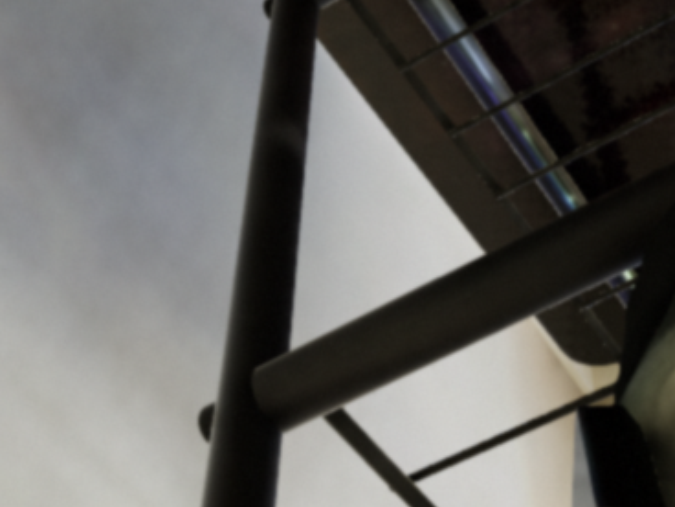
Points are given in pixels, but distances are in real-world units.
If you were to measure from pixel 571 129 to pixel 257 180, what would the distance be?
0.31 meters

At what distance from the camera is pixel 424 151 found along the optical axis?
616 mm

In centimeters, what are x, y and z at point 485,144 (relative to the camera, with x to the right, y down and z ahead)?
(6.8, -5.0, 61.3)

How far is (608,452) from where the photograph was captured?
152 millimetres

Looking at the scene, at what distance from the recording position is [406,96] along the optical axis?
59.8 cm

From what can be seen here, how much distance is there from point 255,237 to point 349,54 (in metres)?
0.29

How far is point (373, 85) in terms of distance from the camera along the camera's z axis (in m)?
0.59

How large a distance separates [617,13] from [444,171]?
0.11 m

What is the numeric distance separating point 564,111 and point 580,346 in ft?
0.48

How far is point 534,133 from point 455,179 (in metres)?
0.06

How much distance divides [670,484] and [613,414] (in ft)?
0.04

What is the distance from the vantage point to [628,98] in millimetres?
595

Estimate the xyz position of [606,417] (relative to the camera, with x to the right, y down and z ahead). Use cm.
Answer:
(3.2, 2.0, 16.1)

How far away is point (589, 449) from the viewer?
15.3 cm

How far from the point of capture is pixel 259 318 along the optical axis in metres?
0.28

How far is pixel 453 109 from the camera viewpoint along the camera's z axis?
1.972 feet

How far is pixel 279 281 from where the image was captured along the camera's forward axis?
297 mm

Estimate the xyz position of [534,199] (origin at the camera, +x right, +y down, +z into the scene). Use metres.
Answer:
(0.094, -0.026, 0.632)
